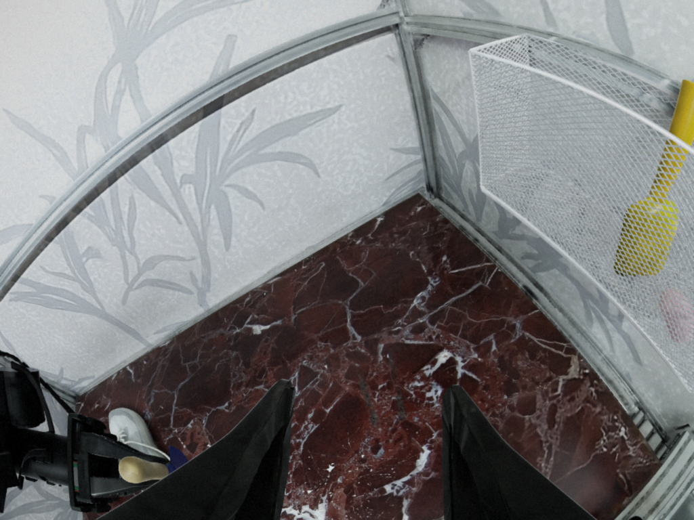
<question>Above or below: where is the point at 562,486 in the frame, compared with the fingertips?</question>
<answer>Below</answer>
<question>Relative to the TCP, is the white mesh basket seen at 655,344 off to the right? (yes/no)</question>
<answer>Yes</answer>
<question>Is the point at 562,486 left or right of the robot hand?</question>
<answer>Right</answer>
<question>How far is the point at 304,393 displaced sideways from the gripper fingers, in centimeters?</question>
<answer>Left 9.4 centimeters</answer>
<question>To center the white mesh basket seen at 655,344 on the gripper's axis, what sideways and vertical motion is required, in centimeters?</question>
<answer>Right 26.5 centimeters; down 5.9 centimeters</answer>
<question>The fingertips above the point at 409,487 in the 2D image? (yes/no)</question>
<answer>Yes</answer>
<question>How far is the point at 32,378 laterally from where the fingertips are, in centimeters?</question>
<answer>Left 33.1 centimeters</answer>
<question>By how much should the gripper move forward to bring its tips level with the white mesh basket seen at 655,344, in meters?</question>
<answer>0.070 meters</answer>
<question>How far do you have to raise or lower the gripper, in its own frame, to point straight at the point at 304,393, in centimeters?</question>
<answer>Down 32.1 centimeters</answer>
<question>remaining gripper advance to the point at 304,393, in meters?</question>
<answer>0.228 meters</answer>
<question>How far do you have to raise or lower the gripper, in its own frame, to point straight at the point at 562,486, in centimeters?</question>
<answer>Down 29.7 centimeters</answer>
